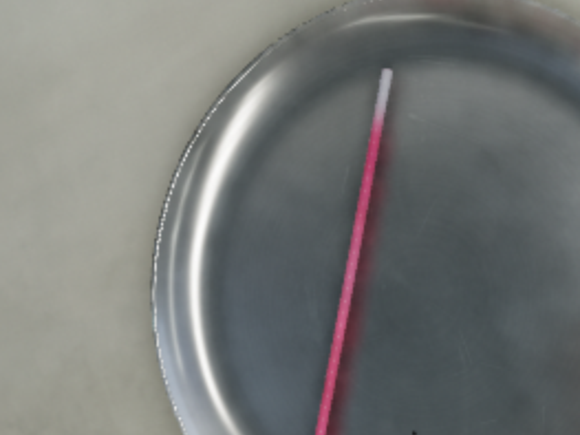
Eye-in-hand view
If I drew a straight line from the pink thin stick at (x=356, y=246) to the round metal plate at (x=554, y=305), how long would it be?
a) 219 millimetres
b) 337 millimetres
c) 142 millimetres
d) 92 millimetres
d
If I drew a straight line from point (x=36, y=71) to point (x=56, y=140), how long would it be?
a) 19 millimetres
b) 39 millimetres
b
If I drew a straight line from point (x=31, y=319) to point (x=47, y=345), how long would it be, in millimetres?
17 millimetres
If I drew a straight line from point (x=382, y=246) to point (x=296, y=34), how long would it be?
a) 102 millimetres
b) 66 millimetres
a
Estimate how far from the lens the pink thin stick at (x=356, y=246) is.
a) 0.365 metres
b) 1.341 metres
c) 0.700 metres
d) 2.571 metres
a
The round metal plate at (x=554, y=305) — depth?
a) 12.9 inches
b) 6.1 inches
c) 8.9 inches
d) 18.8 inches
a
